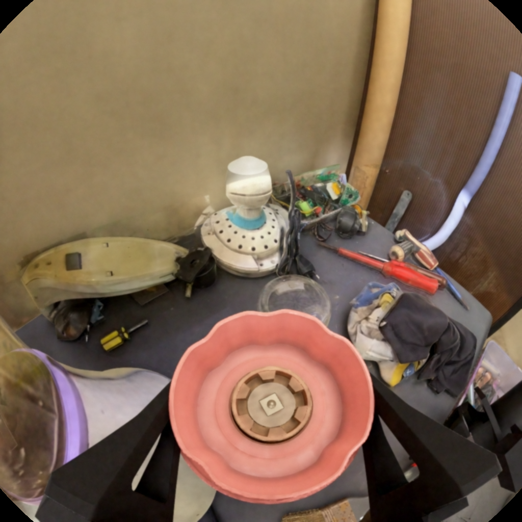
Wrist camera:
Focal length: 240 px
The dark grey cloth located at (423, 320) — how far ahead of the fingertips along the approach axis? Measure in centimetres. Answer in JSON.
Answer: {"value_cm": 11.3}
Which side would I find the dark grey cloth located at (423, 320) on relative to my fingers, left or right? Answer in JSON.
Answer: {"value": "right"}
